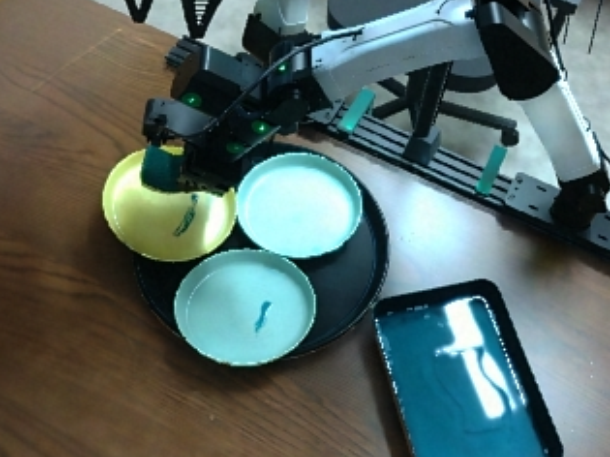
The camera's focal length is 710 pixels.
- what depth is point (117, 132) at
- Approximately 113 centimeters.
- From the camera's point of view, which is nearer: the pale green plate at (210, 312) or point (539, 161)?
- Should be the pale green plate at (210, 312).
- Quick one: depth of point (487, 142)?
- Roughly 211 centimeters from the viewpoint.
